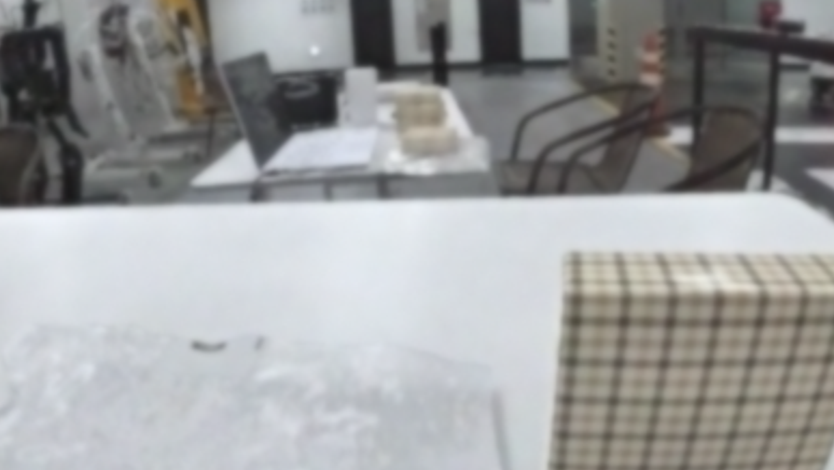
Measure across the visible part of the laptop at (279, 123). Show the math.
Actual size ≈ 29.1 cm
Edge pixels: (224, 85), (346, 170)
Size in pixels = √((346 - 224)² + (170 - 85)²) = 149 px
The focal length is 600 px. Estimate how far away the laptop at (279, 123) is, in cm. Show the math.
Depth = focal length × actual size / size in pixels = 600 × 29.1 / 149 = 117.2 cm
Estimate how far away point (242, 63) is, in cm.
122.1
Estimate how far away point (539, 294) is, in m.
0.38
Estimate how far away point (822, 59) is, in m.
1.03
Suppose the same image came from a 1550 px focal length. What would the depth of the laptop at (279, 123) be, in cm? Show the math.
Depth = focal length × actual size / size in pixels = 1550 × 29.1 / 149 = 302.7 cm
